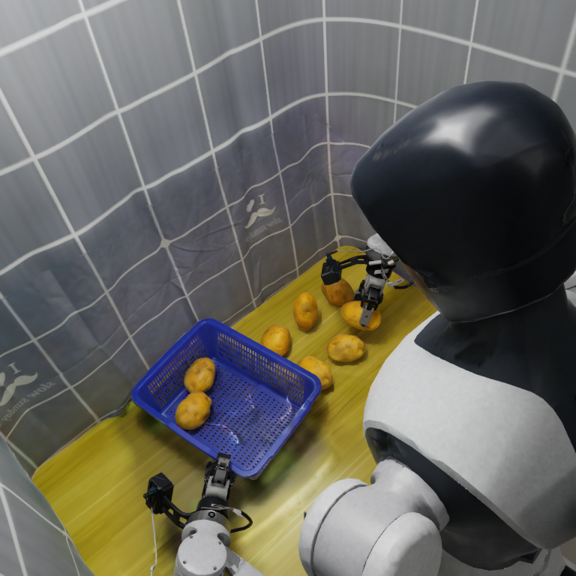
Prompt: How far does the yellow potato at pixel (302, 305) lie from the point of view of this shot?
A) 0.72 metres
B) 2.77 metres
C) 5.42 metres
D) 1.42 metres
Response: D) 1.42 metres

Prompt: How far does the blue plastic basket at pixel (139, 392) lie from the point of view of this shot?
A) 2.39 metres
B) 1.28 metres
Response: B) 1.28 metres

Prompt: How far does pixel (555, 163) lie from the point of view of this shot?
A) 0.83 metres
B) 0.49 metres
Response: B) 0.49 metres

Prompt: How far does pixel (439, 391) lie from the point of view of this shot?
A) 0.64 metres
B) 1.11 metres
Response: A) 0.64 metres

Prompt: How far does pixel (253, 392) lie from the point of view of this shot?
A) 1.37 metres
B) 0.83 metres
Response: A) 1.37 metres

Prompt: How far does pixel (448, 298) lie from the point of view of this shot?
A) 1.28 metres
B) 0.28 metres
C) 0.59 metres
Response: C) 0.59 metres

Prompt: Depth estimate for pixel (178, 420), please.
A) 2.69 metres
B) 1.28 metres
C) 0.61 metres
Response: B) 1.28 metres

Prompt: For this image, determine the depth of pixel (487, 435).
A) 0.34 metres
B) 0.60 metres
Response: B) 0.60 metres

